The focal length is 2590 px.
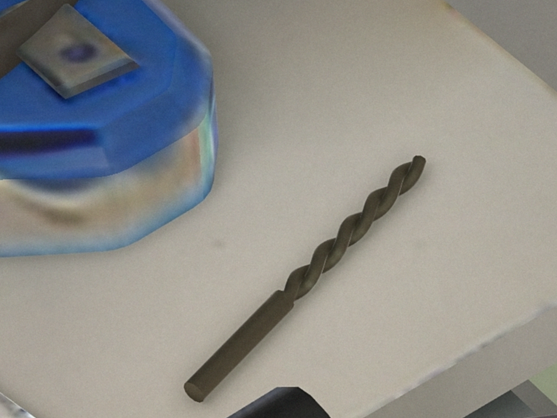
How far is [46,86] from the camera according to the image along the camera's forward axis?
546 mm

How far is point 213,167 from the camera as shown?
1.852 feet

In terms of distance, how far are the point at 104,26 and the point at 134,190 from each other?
0.127 ft

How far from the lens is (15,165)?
1.763 ft

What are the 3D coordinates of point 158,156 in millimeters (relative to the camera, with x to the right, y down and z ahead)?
(-25, -11, 544)

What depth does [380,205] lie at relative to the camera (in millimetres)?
554

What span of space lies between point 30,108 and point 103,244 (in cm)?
3.3

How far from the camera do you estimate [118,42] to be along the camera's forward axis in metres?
0.555

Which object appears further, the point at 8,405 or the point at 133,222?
the point at 133,222

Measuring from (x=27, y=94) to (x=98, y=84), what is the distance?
15 mm

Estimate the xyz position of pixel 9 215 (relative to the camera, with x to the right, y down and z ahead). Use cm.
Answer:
(-5.7, 0.1, 54.5)

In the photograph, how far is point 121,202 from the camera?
1.787 feet

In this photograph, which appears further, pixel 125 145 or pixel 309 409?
pixel 125 145

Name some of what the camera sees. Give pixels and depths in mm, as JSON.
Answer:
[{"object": "blue tape measure", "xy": [111, 94], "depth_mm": 545}]

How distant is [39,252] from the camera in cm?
55.2

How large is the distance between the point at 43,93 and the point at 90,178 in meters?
0.022

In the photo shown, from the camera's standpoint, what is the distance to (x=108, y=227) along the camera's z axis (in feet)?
1.799
